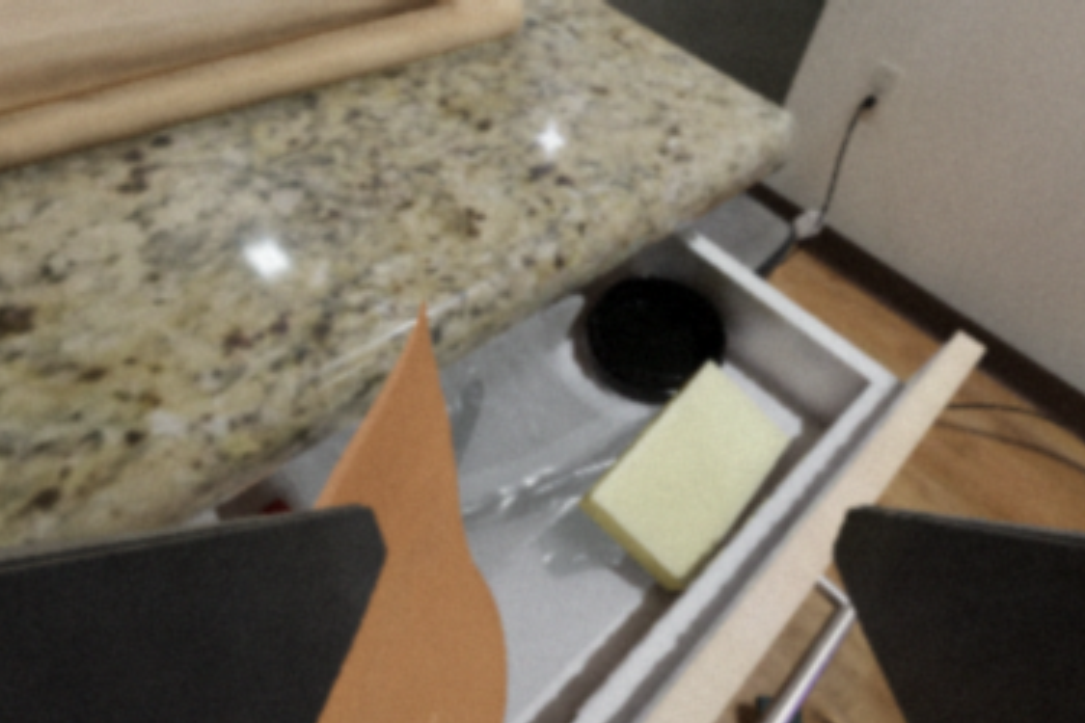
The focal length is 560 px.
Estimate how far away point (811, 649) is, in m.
0.250
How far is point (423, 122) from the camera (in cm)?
28.4
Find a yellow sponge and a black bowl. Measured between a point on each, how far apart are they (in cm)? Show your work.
Yellow sponge: pixel (692, 446), depth ≈ 30.3 cm
Black bowl: pixel (629, 351), depth ≈ 38.1 cm
Offset in the image plane ≈ 6.8 cm
Depth offset = 38.1 - 30.3 = 7.8 cm
Distance = √(offset in the image plane² + depth offset²) = √(6.8² + 7.8²) = 10.3 cm
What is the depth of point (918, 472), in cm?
128.4
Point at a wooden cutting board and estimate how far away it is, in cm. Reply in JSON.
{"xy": [354, 50], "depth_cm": 28.4}
